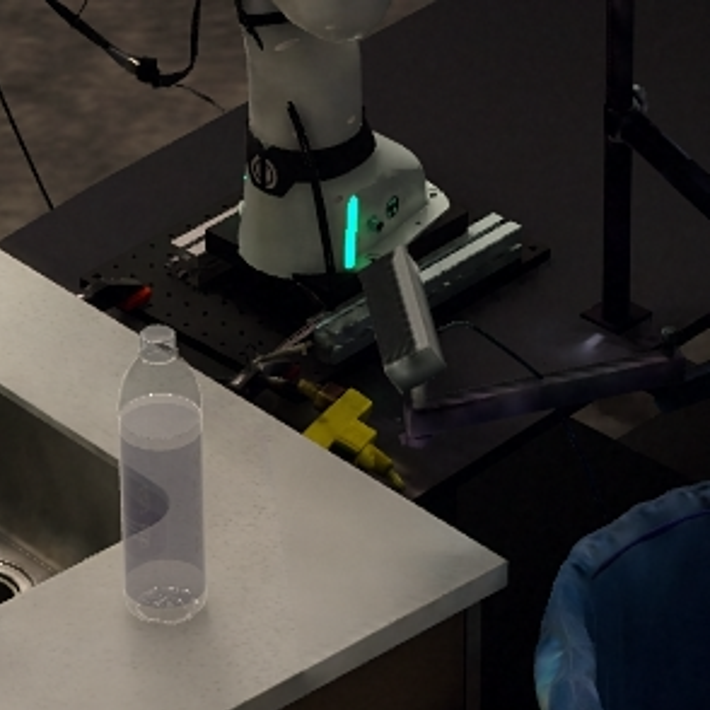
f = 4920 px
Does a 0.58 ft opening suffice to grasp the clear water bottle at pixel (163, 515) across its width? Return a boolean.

True

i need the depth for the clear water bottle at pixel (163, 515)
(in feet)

13.8 ft.

